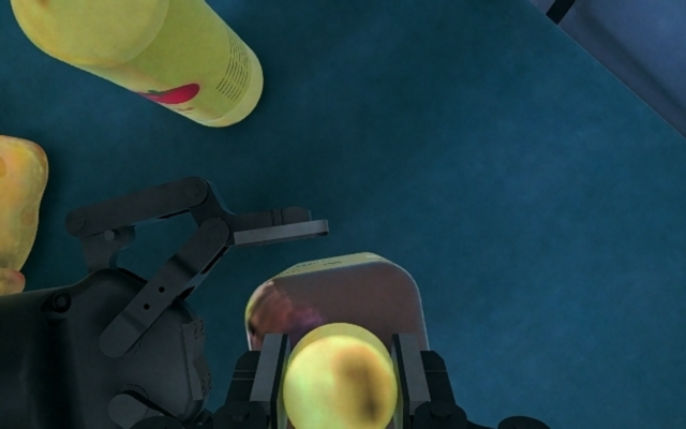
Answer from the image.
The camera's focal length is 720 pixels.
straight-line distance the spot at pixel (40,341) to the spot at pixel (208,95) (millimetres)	154
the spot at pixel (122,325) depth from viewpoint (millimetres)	282
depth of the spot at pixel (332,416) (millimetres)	185
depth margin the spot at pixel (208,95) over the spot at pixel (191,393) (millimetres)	82
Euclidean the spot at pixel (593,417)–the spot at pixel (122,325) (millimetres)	289
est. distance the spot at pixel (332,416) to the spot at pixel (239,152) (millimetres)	289
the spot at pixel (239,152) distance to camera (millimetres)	452
